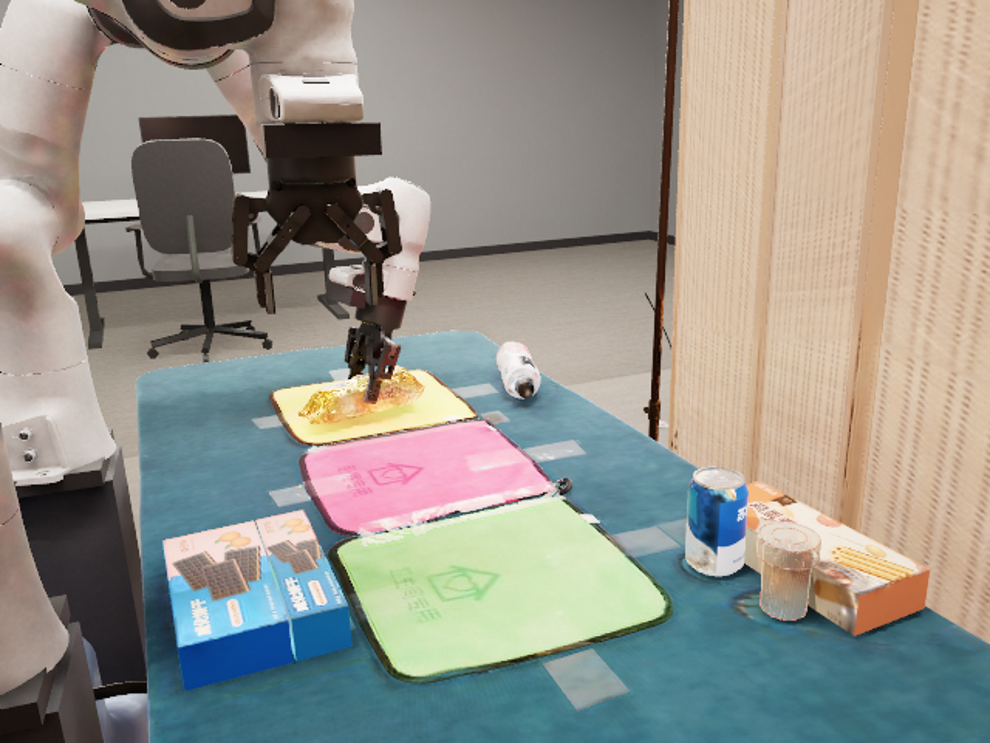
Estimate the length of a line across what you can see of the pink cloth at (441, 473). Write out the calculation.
True size ≈ 29.1 cm
Edges: (317, 494), (527, 459)
Apparent size = √((527 - 317)² + (494 - 459)²) = 213 px
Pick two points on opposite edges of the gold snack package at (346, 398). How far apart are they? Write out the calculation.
True size ≈ 19.4 cm
Edges: (300, 410), (418, 380)
Apparent size = √((418 - 300)² + (410 - 380)²) = 122 px
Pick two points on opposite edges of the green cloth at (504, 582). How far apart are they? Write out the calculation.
True size ≈ 28.7 cm
Edges: (365, 610), (628, 558)
Apparent size = √((628 - 365)² + (610 - 558)²) = 268 px
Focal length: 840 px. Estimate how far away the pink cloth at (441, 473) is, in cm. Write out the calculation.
Depth = focal length · true size / apparent size = 840 · 29.1 / 213 = 114.8 cm
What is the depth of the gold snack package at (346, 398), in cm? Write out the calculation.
Depth = focal length · true size / apparent size = 840 · 19.4 / 122 = 133.6 cm
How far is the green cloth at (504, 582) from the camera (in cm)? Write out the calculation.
Depth = focal length · true size / apparent size = 840 · 28.7 / 268 = 90.0 cm
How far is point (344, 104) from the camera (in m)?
0.64
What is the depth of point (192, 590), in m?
0.80
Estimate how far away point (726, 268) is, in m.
1.99
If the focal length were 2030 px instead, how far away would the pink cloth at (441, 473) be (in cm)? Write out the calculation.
Depth = focal length · true size / apparent size = 2030 · 29.1 / 213 = 277.3 cm
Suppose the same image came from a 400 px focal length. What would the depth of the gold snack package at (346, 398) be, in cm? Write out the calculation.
Depth = focal length · true size / apparent size = 400 · 19.4 / 122 = 63.6 cm
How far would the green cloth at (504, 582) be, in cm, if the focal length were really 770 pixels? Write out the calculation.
Depth = focal length · true size / apparent size = 770 · 28.7 / 268 = 82.5 cm
